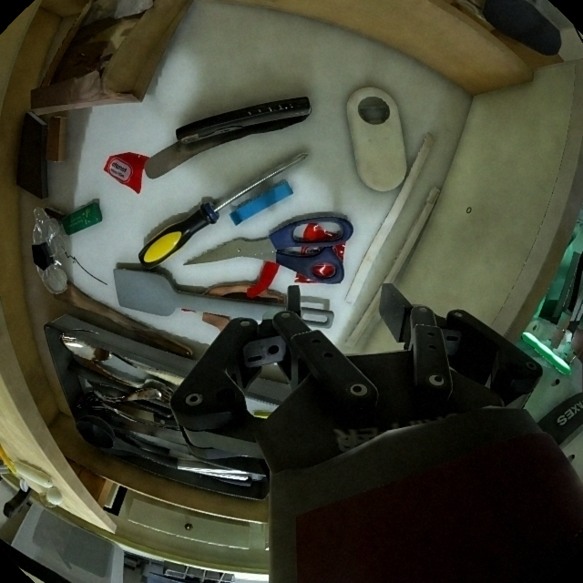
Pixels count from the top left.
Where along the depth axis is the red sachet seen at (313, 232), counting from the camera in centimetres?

The depth is 25.6 centimeters.

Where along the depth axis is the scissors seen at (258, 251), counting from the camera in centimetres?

The depth is 26.2 centimeters.

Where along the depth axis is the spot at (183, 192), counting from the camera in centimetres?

The depth is 24.0 centimeters.

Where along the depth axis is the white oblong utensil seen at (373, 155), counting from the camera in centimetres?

The depth is 21.8 centimeters.

